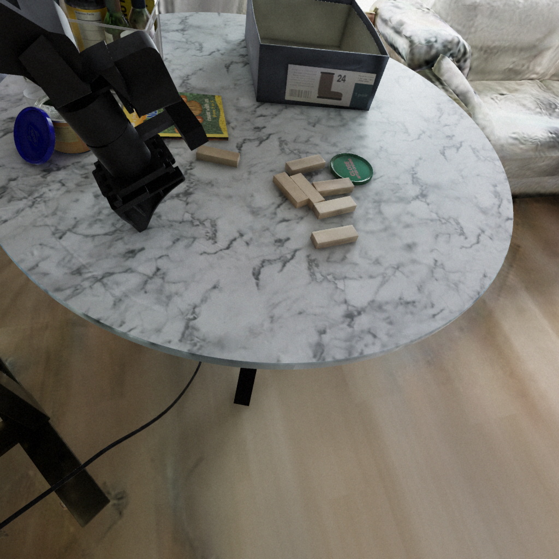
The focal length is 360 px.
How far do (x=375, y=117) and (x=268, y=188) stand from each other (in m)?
0.367

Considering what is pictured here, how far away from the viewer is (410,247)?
0.618m

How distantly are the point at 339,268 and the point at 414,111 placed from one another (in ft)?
1.781

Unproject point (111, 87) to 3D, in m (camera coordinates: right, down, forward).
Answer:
(-0.169, -0.193, 0.367)

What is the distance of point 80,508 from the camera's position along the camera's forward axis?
0.886m

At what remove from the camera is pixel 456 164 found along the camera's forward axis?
77.7 centimetres

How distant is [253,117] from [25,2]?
1.630 ft

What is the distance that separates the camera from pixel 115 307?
47.7 cm

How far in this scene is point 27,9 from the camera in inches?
11.80

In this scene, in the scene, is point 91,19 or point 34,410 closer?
point 91,19

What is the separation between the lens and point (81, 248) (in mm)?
520

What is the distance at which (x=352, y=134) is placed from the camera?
78.3 cm

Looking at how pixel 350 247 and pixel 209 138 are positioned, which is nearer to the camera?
pixel 350 247

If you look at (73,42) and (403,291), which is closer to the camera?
(73,42)

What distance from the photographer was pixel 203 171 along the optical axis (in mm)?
649

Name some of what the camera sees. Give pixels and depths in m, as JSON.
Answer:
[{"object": "green round lid", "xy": [342, 166], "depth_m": 0.708}, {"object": "blue lid", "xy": [30, 129], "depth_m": 0.582}, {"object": "wooden block", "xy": [202, 152], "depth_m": 0.655}, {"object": "storage box", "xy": [349, 73], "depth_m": 0.767}]

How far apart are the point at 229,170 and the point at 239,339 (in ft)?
1.095

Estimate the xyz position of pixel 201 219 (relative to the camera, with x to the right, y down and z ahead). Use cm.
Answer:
(-12.6, -9.7, 58.5)
